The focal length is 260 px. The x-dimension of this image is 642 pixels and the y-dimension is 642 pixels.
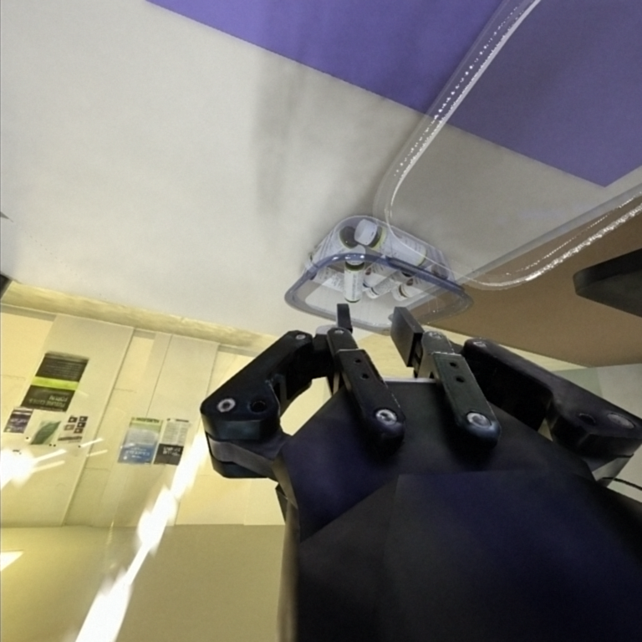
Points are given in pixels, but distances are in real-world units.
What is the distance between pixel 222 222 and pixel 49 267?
421 mm

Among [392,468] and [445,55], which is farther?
[445,55]

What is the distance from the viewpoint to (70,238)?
360mm

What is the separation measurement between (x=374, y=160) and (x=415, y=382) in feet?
0.579

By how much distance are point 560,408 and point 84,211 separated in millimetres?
441

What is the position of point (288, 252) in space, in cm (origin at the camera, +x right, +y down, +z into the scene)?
(-4.1, -8.7, 32.7)

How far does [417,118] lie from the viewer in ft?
0.543

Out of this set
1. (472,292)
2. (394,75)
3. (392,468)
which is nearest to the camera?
(392,468)

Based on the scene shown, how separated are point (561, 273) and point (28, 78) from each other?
2.037 m

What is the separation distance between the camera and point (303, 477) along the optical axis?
6.2 cm

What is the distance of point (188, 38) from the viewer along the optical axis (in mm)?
142

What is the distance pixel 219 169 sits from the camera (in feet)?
0.725

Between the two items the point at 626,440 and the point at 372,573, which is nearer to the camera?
the point at 372,573

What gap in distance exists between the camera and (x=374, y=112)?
0.165m

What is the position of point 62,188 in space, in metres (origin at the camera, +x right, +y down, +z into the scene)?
(-0.268, -0.137, 0.267)

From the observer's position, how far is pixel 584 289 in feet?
0.964

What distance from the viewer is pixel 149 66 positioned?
0.157 meters
